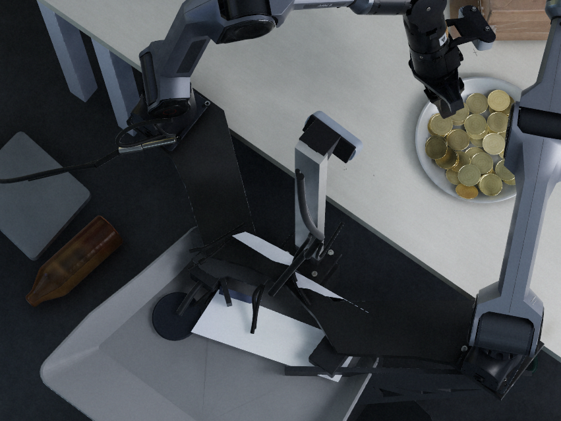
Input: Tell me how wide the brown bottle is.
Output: 0.07 m
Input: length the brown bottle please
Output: 0.21 m
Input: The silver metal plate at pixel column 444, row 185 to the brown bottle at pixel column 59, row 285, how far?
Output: 0.97 m
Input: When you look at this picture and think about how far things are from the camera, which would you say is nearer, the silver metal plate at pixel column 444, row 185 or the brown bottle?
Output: The silver metal plate
